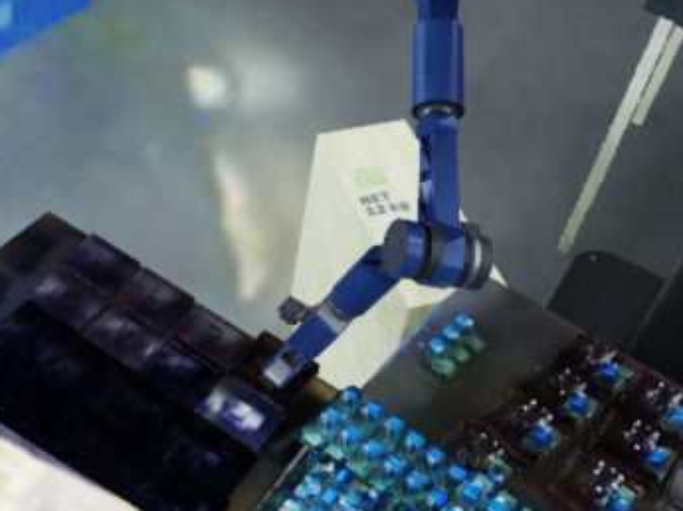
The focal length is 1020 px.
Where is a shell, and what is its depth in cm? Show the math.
Pixel: (185, 373)
Edge pixels: (154, 352), (210, 389)
Size in the image = √((210 - 154)² + (389 - 352)²) = 67 px
Real size ≈ 9.1 cm
Distance from the camera = focal length × real size / size in the image = 1020 × 9.1 / 67 = 138.5 cm
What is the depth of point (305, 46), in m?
3.044
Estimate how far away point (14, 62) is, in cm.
287.4
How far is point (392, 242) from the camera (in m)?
1.076
